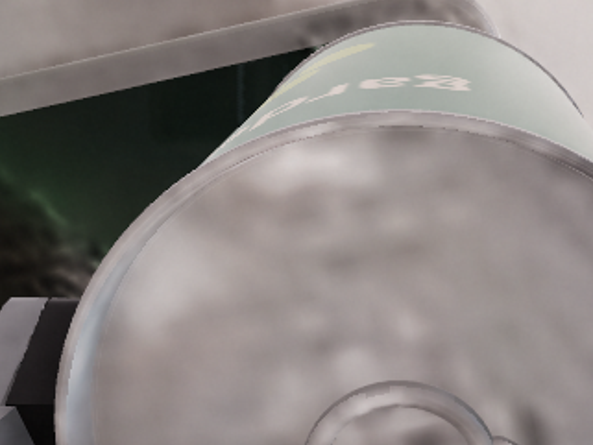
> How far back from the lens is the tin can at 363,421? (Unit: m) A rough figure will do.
0.10 metres.
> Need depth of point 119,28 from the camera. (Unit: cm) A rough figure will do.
21 centimetres.
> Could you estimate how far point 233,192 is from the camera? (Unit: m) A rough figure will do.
0.09 metres.
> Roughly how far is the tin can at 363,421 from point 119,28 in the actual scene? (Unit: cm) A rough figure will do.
13 centimetres.
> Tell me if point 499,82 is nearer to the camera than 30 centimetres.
Yes.
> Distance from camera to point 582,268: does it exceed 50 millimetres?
Yes.
